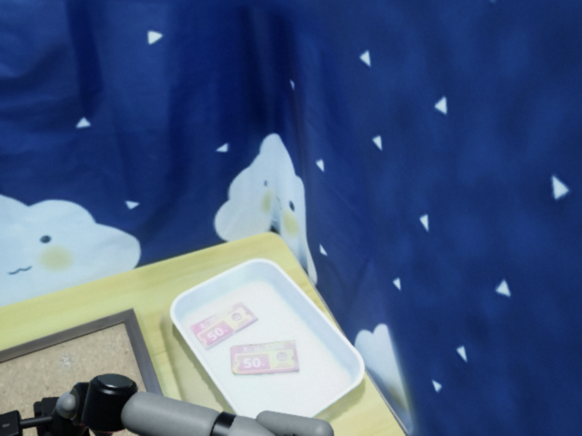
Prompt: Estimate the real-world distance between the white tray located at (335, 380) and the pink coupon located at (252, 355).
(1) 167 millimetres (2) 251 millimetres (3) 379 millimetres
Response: 1

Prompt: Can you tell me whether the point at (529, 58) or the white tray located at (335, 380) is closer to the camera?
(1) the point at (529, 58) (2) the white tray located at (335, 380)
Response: 1

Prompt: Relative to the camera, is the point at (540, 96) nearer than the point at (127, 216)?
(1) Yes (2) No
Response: 1

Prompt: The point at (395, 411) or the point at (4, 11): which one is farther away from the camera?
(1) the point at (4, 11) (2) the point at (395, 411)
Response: 2

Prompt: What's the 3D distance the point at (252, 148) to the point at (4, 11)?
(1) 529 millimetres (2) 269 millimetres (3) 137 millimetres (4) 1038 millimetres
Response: 1

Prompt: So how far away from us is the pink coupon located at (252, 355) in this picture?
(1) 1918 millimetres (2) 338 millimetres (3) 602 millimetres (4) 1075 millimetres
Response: 4

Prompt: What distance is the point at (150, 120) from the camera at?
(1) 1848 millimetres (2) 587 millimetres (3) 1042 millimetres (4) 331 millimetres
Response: 3

